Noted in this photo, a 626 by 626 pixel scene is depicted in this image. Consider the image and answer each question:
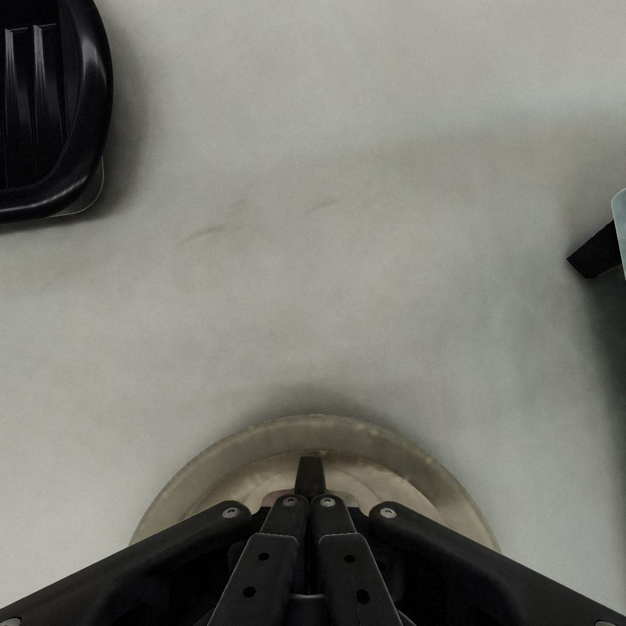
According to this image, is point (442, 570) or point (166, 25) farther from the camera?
point (166, 25)

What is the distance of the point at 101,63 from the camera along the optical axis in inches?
5.58

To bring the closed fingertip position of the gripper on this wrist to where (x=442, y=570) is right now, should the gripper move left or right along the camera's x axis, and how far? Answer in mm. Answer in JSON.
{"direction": "right", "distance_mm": 33}

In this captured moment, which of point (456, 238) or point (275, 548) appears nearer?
point (275, 548)

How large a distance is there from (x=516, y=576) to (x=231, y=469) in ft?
0.306

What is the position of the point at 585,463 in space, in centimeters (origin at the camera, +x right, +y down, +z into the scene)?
(14.7, 8.1, 15.0)

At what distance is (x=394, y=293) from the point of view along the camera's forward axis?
159 millimetres

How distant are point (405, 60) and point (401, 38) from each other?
0.051 feet

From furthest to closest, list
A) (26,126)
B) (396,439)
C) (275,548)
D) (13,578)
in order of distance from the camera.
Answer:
(26,126), (13,578), (396,439), (275,548)

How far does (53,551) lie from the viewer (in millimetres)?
145

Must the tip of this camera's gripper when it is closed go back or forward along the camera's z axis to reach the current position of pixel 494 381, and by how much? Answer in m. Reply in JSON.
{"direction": "forward", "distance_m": 0.020}

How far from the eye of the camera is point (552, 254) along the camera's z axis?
16.2 cm

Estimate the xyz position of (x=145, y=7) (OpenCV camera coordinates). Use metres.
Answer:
(-0.106, -0.193, 0.177)

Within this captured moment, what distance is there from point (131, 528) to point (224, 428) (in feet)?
0.226

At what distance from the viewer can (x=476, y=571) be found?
6.4 centimetres

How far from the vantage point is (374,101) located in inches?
6.74

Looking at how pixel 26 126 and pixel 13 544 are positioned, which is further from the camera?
pixel 26 126

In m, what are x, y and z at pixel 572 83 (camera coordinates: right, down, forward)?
(0.160, -0.142, 0.173)

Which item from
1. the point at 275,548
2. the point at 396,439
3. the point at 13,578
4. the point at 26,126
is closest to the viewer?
the point at 275,548

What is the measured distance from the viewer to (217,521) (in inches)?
3.20

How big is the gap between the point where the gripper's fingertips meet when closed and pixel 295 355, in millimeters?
60

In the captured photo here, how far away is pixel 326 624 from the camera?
54 mm

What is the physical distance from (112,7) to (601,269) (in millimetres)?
331

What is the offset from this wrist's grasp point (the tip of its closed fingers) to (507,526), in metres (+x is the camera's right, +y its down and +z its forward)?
(0.103, 0.033, 0.012)

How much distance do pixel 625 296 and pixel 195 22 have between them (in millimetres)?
307

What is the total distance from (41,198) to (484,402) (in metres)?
0.246

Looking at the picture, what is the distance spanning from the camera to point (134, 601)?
0.062 metres
